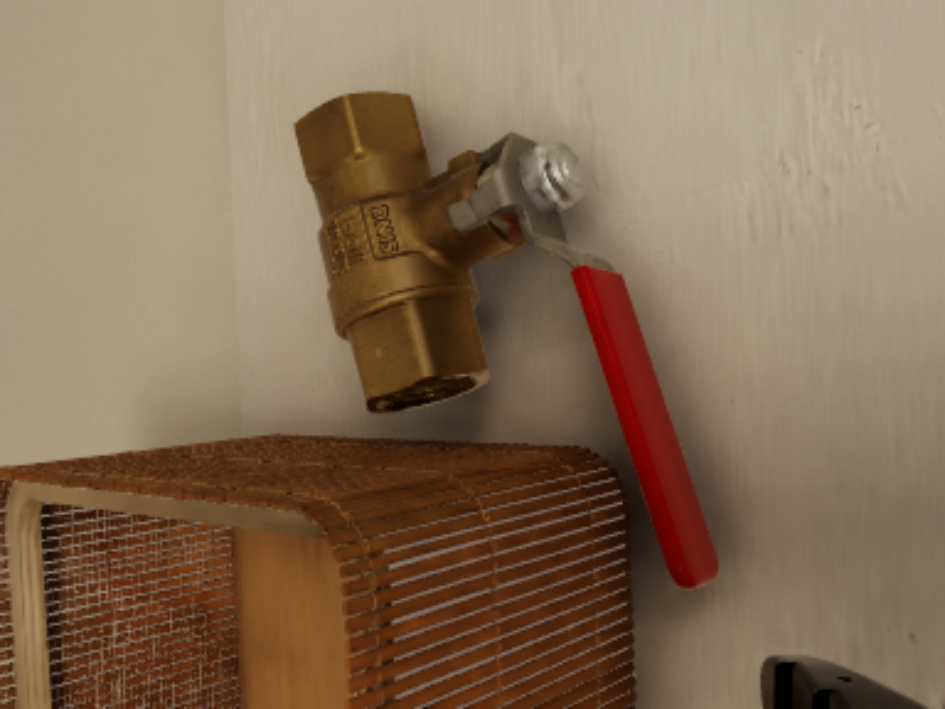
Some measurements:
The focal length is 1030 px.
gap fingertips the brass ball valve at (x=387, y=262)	4.0 in
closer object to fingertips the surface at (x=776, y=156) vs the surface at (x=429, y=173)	the surface at (x=776, y=156)
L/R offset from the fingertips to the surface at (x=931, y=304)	right by 1.9 in
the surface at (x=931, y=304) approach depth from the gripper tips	1.8 in
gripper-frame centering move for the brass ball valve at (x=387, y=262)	left by 1.7 in, then up by 1.9 in
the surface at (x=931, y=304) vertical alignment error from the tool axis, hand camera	up by 1.6 in
